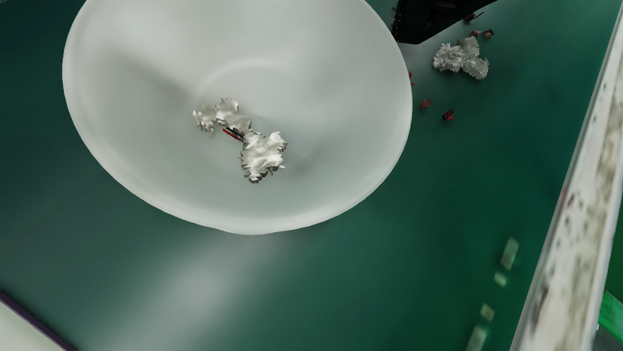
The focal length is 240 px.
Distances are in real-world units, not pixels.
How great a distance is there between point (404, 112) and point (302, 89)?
45 mm

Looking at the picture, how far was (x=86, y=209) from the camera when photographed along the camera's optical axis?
100mm

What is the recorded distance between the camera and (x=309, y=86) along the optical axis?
0.316 feet

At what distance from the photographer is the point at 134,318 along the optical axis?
0.093m

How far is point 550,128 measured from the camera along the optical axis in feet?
0.574

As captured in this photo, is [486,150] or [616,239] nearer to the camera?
[486,150]

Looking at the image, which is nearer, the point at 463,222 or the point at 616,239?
the point at 463,222

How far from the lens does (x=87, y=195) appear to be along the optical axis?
0.332 feet

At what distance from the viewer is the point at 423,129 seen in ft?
0.491

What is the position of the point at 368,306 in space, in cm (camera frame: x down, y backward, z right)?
(6.2, -11.3, 2.7)

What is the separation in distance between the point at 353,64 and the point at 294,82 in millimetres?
24

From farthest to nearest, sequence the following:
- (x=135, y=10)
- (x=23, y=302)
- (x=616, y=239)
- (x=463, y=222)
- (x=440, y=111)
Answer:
(x=616, y=239)
(x=440, y=111)
(x=463, y=222)
(x=23, y=302)
(x=135, y=10)

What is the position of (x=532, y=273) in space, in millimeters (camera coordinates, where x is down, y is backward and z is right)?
(56, -137, 126)

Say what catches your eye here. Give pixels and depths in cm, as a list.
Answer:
- crumpled scraps (258, 147): 8.0 cm

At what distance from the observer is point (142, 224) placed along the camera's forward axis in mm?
103

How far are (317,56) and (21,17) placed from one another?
0.488 ft

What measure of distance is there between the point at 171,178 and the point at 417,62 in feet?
0.557

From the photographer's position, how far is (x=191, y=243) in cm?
10.5
